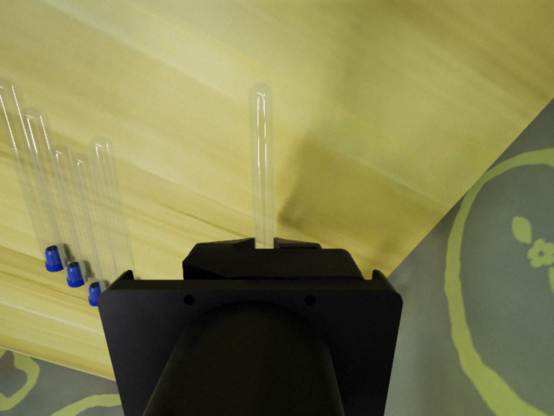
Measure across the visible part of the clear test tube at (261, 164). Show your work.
Real span: about 1.5 cm
Edges: (250, 164), (275, 164)
Span in pixels = 275 - 250 = 25 px
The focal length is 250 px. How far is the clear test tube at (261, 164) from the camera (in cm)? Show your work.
Depth = focal length * real span / span in pixels = 250 * 1.5 / 25 = 15.0 cm
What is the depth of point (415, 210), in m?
0.21
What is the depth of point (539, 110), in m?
0.17
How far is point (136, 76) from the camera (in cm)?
17.1
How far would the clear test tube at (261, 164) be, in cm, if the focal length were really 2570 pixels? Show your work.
Depth = focal length * real span / span in pixels = 2570 * 1.5 / 25 = 154.2 cm
